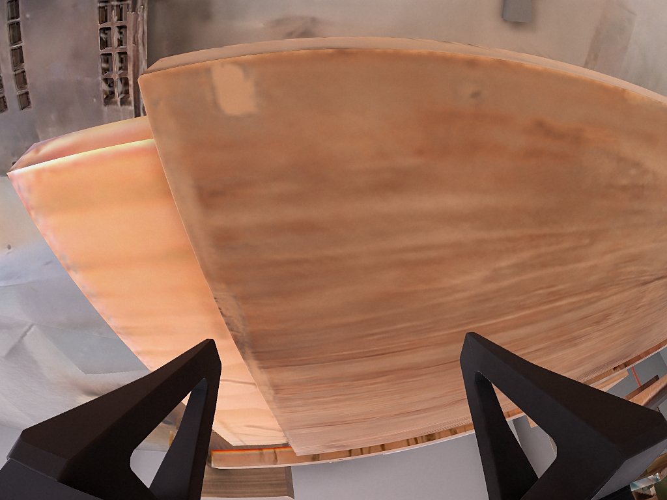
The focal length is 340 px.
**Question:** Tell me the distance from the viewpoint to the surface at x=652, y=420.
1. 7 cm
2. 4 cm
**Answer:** 2

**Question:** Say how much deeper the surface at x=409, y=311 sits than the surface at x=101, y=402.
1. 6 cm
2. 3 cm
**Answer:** 1

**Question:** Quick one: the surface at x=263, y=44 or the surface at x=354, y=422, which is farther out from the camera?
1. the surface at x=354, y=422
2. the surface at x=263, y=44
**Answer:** 1

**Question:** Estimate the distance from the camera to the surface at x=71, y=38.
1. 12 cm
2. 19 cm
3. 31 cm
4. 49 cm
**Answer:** 4

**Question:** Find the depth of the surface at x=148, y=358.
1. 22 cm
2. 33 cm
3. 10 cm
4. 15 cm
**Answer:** 4

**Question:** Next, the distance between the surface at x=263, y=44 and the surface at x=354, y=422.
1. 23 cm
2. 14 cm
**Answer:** 1

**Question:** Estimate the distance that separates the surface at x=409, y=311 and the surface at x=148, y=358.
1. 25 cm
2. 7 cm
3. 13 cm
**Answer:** 3

